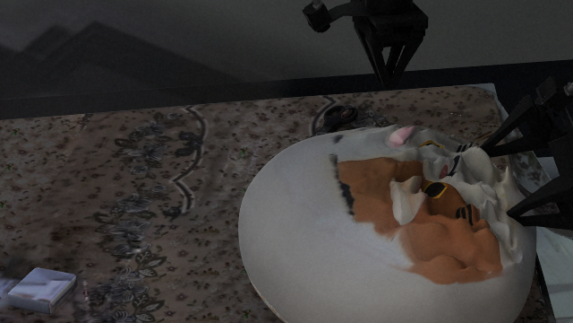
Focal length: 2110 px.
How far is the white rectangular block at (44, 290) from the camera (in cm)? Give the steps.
True span ≈ 5.8 cm
Edge pixels: (16, 286), (68, 295)
Apparent span = √((68 − 16)² + (295 − 286)²) = 53 px
Distance = focal length × true span / apparent span = 2110 × 5.8 / 53 = 230.9 cm
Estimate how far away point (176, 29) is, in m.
3.805
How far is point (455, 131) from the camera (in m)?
2.607
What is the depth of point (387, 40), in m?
2.500
